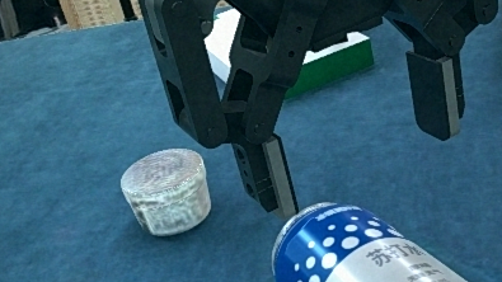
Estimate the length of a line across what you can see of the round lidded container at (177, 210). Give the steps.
Actual size ≈ 4.9 cm
Edge pixels: (139, 224), (209, 200)
Size in the image = √((209 − 139)² + (224 − 200)²) = 74 px
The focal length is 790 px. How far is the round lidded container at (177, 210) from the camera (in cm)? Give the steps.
Distance from the camera = focal length × actual size ÷ size in the image = 790 × 4.9 ÷ 74 = 52.3 cm
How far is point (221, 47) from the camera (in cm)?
72.0
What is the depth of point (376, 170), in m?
0.526
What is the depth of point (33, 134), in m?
0.724
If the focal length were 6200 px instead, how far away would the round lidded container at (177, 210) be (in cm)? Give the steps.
Distance from the camera = focal length × actual size ÷ size in the image = 6200 × 4.9 ÷ 74 = 410.5 cm
